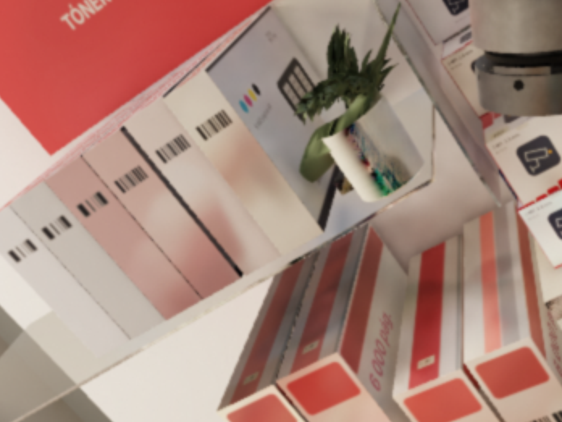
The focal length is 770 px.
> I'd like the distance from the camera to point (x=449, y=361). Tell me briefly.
About 96.2 cm from the camera.
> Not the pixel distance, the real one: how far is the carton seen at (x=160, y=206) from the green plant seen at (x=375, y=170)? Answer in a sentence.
It's about 26.3 cm.
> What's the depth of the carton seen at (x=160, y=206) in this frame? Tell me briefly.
Around 92.6 cm.
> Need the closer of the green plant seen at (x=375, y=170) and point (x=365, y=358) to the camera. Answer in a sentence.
The green plant seen at (x=375, y=170) is nearer the lens.
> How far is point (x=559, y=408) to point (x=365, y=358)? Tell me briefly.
Straight line: 25.7 cm.
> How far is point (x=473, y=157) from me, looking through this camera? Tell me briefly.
Approximately 92.5 cm.
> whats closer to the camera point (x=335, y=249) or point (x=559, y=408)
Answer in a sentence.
Point (x=559, y=408) is nearer the lens.
